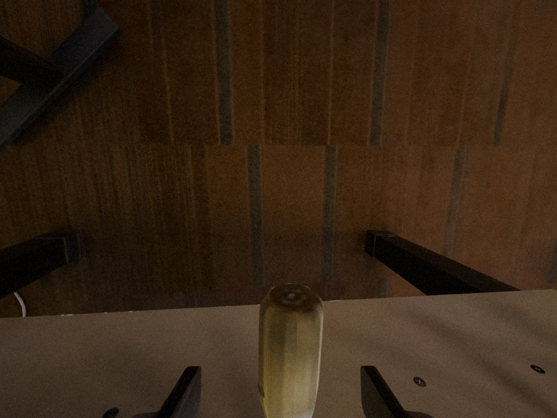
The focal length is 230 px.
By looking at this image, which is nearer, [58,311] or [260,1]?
[260,1]

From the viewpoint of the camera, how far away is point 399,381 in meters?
0.269

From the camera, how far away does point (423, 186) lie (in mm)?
1033

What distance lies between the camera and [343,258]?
3.438 feet

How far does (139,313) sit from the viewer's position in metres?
0.379

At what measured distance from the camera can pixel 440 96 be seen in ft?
3.169

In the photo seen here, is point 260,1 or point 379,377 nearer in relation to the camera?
point 379,377

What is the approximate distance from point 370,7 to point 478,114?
2.151 ft

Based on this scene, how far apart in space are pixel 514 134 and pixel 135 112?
162.1 cm

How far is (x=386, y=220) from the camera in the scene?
1.041 m

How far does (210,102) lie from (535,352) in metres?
1.016

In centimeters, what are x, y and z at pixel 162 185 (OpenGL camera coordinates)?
(-45.1, 9.3, -88.5)

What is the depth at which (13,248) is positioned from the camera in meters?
0.702

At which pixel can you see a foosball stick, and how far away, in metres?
(290, 312), 0.116 metres

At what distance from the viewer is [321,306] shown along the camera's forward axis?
12.8 centimetres

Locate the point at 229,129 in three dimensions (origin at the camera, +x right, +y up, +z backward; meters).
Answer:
(-0.190, 0.310, -0.879)

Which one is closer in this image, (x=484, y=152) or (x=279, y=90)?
(x=279, y=90)

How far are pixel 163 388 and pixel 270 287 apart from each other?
0.793 meters
